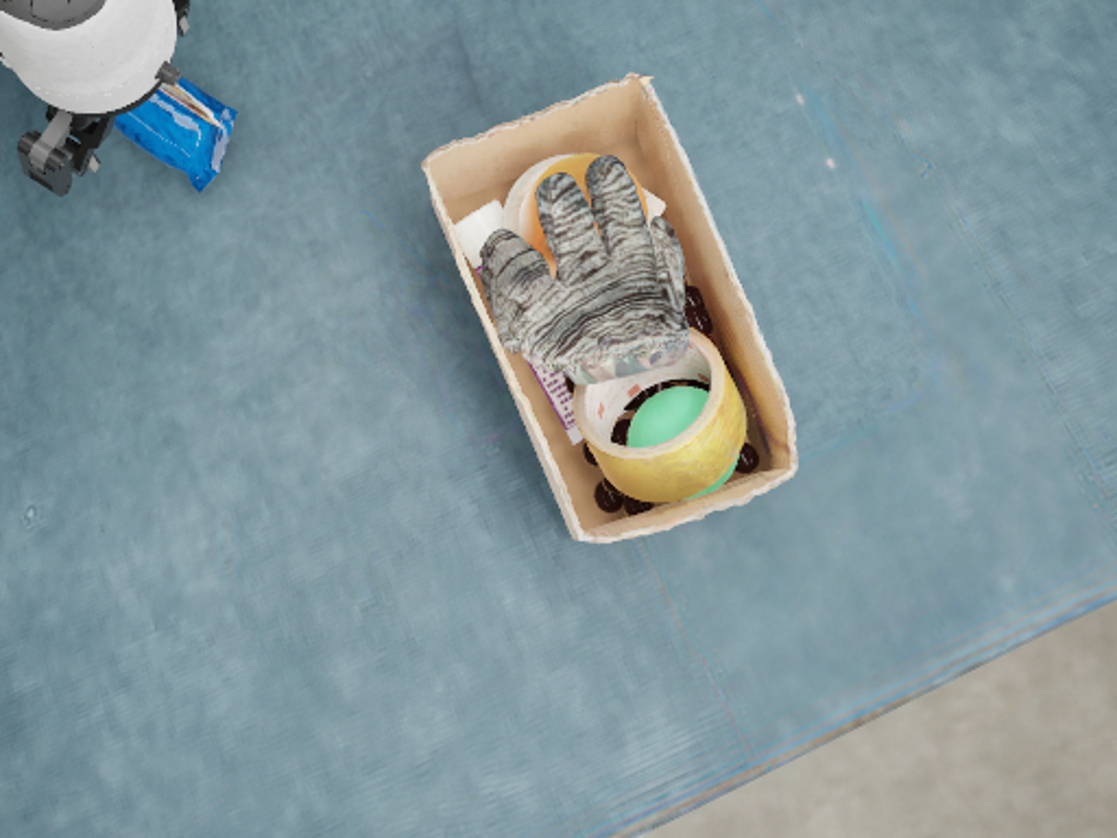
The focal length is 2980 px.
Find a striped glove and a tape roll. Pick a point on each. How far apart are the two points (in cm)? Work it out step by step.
Striped glove: at (633, 317), depth ≈ 164.7 cm
Tape roll: at (627, 468), depth ≈ 165.0 cm
Difference in the image plane ≈ 8.3 cm
Depth difference = 165.0 - 164.7 = 0.3 cm
Distance = √(difference in the image plane² + depth difference²) = √(8.3² + 0.3²) = 8.3 cm
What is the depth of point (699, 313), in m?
1.73
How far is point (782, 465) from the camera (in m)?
1.65
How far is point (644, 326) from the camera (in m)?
1.64
